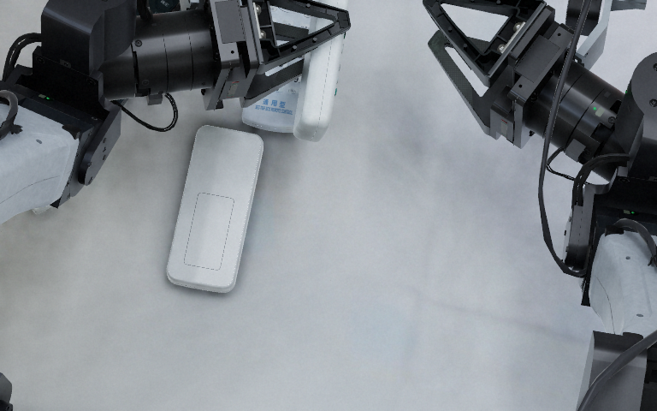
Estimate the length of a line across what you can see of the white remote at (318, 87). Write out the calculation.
True size ≈ 7.2 cm
Endpoints: (310, 141), (325, 42)
Size in pixels = √((325 - 310)² + (141 - 42)²) = 100 px
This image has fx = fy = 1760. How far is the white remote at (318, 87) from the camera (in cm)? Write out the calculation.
Distance from the camera = focal length × true size / size in pixels = 1760 × 7.2 / 100 = 126.7 cm
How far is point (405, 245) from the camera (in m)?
1.401
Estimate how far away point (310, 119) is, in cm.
123.9
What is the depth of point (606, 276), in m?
1.111
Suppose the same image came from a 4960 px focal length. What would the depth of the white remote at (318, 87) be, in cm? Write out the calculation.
Distance from the camera = focal length × true size / size in pixels = 4960 × 7.2 / 100 = 357.1 cm
